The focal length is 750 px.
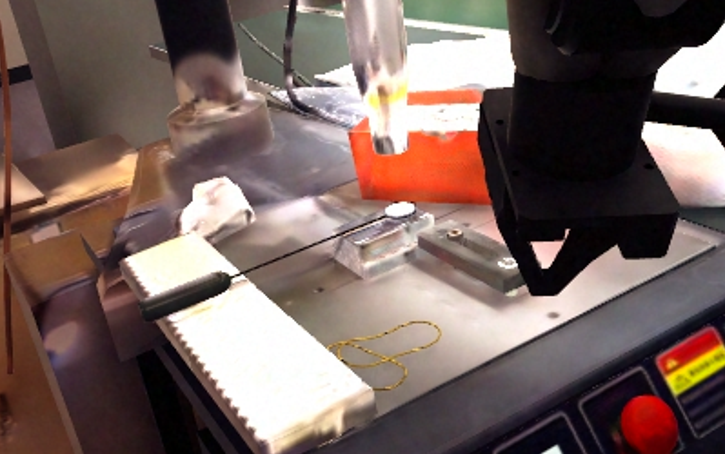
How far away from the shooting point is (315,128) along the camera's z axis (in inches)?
36.75

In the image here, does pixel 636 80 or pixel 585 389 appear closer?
pixel 636 80

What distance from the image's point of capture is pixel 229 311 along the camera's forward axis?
0.54 m

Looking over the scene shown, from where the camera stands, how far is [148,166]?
87.6 cm

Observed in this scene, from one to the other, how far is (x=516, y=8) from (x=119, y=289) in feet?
1.68

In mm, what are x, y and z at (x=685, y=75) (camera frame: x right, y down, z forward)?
(314, -150, 765)

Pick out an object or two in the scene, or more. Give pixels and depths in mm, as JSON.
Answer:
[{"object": "metal clamp bar", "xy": [498, 273], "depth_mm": 526}, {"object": "shiny rectangular block", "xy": [362, 253], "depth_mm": 585}, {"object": "cable", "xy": [291, 24], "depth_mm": 953}, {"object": "white rag", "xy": [213, 209], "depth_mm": 688}, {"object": "white foam strip", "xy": [280, 418], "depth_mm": 426}]

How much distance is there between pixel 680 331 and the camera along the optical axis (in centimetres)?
50.0

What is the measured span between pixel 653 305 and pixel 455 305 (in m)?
0.13

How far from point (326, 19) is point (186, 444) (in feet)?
3.62

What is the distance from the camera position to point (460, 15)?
63.38 inches

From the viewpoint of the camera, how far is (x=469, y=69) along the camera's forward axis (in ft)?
3.39

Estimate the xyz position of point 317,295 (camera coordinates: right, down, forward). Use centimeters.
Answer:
(-3.6, 5.2, 58.0)

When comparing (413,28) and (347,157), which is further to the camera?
(413,28)

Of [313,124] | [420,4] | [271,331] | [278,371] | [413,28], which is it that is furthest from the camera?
[420,4]

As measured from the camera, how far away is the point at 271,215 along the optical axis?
72.8 centimetres

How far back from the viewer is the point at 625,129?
1.054 feet

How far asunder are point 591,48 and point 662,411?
0.27 metres
